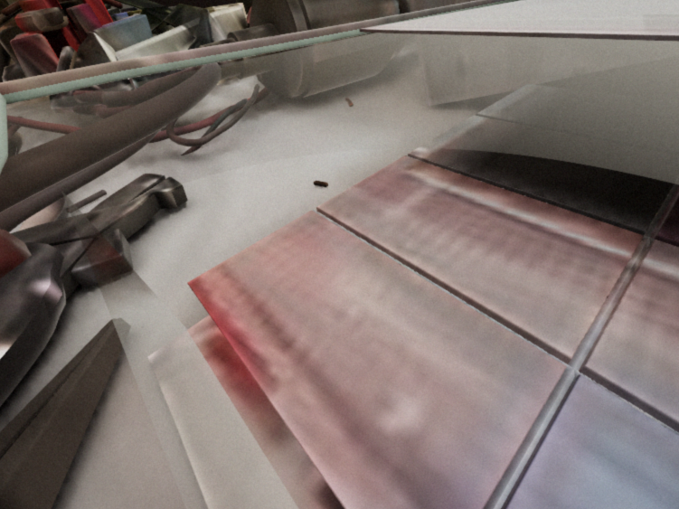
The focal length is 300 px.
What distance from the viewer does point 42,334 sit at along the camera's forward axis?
6.1cm

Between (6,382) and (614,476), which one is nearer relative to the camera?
(614,476)

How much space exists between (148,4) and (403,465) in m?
0.31

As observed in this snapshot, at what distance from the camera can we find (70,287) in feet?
0.24

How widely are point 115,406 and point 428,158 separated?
80 millimetres

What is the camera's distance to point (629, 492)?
2.6 centimetres

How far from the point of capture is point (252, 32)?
0.14 metres

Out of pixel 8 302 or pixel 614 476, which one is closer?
pixel 614 476

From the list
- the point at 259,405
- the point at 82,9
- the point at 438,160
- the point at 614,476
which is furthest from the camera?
the point at 82,9

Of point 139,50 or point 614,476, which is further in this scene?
point 139,50

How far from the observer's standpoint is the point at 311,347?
40 millimetres

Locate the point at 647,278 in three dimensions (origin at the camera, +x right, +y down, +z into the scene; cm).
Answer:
(4.1, 0.3, 4.0)

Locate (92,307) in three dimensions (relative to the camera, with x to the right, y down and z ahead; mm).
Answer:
(-59, 13, 73)

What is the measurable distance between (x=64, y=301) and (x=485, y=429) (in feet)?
0.28

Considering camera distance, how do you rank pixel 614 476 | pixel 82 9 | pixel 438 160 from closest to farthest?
pixel 614 476, pixel 438 160, pixel 82 9

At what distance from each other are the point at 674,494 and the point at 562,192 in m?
0.04

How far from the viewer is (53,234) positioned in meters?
0.08

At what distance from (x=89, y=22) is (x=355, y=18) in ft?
0.46

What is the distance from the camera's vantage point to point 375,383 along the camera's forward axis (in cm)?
3.5

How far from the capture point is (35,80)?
33 millimetres

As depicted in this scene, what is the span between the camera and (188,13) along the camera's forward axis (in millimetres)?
187

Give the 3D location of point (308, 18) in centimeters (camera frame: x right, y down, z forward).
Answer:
(-1.3, -10.0, 12.9)

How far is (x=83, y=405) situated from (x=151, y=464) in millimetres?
15
